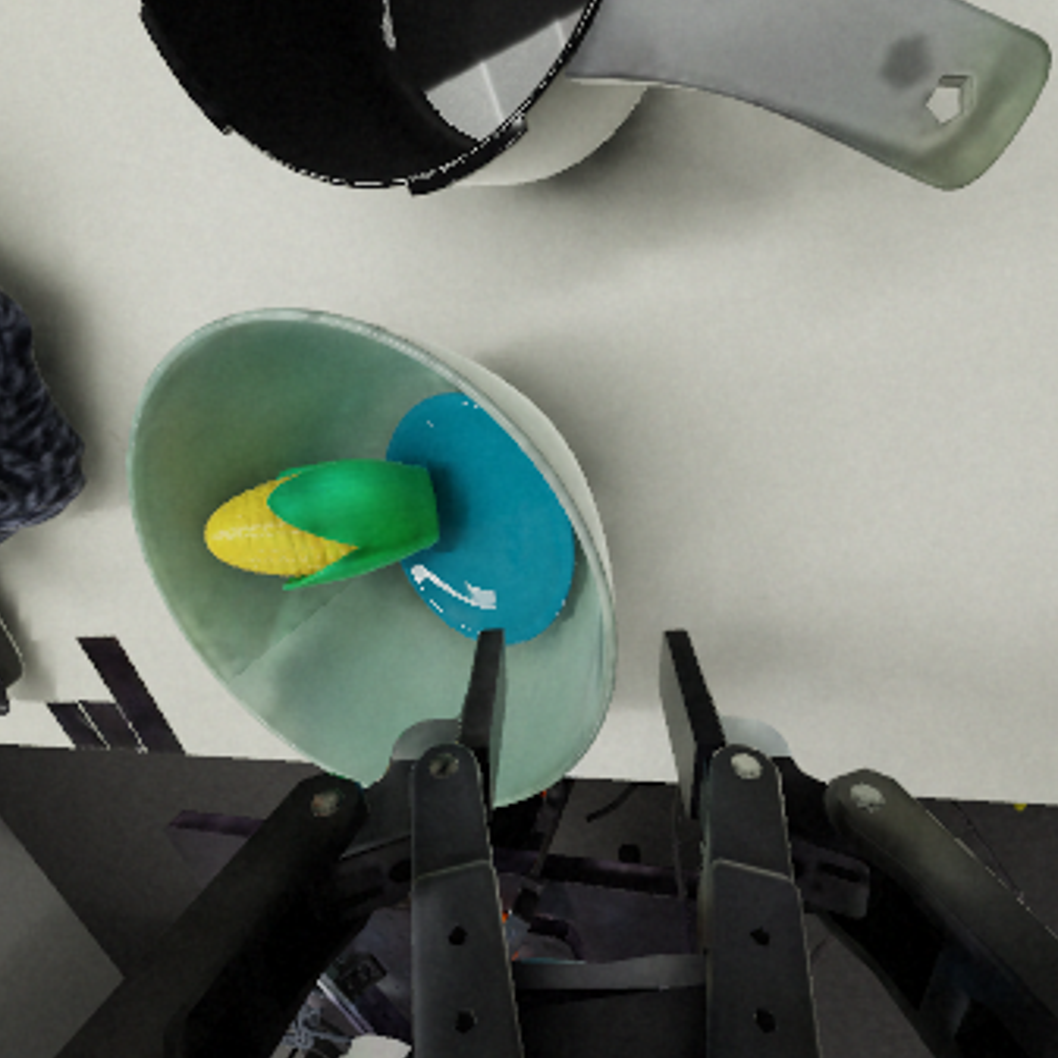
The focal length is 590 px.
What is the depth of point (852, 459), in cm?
19.3
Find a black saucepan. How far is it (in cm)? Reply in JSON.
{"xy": [485, 32], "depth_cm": 17.9}
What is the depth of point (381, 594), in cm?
25.4
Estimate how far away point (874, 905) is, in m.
0.100
